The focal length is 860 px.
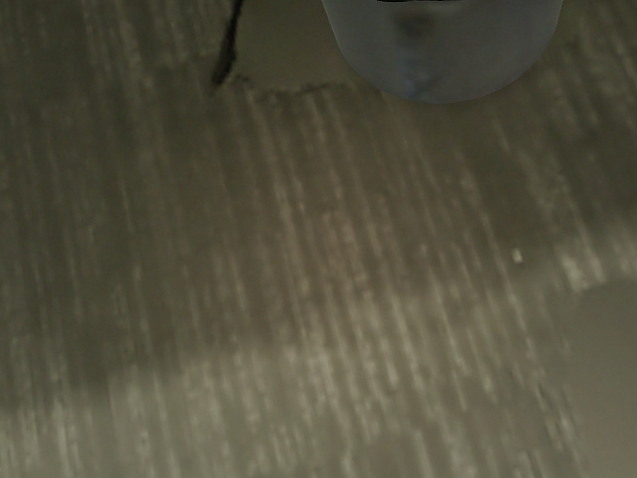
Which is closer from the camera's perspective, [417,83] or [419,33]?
[419,33]

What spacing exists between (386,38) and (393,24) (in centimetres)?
2.2

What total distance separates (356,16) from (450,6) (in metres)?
0.071

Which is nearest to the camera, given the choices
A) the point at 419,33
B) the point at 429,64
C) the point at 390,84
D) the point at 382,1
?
the point at 382,1

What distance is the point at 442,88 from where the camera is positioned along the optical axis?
2.019 feet

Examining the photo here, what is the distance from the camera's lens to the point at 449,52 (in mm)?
568

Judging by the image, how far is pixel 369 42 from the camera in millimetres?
586

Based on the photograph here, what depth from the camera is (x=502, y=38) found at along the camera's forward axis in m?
0.566

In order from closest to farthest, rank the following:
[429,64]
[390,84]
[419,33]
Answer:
[419,33] < [429,64] < [390,84]

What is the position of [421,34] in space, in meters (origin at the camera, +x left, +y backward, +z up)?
(-0.066, -0.548, 0.130)

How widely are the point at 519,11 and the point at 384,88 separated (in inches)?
5.14

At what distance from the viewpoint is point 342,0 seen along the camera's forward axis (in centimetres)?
55.4

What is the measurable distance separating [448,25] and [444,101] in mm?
105

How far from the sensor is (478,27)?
0.542m

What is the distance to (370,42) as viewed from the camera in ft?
1.918

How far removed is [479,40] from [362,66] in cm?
10.5

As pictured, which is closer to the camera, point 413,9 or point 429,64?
point 413,9

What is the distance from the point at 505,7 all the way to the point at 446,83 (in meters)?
0.088

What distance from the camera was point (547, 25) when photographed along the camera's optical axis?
60.1 cm

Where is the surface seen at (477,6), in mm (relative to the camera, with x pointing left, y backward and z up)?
(-96, -519, 140)

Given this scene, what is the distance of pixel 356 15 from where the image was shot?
559mm

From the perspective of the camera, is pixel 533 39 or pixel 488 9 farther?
pixel 533 39

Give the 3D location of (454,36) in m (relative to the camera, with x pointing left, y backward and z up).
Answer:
(-0.086, -0.549, 0.129)
